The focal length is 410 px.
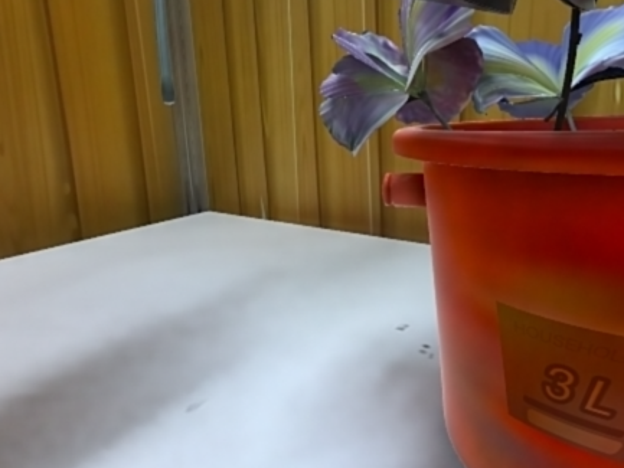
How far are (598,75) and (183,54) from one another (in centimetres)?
71.1

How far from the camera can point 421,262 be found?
1.521 ft

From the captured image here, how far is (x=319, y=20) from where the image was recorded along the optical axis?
570 millimetres

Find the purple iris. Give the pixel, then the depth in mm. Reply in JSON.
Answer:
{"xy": [440, 29], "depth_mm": 183}

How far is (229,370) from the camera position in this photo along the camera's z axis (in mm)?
293

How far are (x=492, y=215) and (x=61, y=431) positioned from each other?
0.840 feet

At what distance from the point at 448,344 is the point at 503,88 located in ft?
0.609

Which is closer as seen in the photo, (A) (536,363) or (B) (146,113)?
(A) (536,363)

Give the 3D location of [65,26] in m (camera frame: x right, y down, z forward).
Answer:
(-0.378, -0.328, 0.646)

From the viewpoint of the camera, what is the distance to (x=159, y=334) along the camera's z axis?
0.350 m

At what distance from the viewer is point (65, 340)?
354mm

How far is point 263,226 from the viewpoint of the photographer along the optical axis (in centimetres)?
67.2

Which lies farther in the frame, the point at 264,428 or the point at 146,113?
the point at 146,113

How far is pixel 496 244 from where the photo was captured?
0.138 m

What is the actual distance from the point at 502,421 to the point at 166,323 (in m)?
0.285

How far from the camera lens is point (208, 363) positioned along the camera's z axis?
0.997ft

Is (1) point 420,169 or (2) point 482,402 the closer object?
(2) point 482,402

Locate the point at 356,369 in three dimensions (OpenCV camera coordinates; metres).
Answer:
(0.032, 0.087, 0.281)
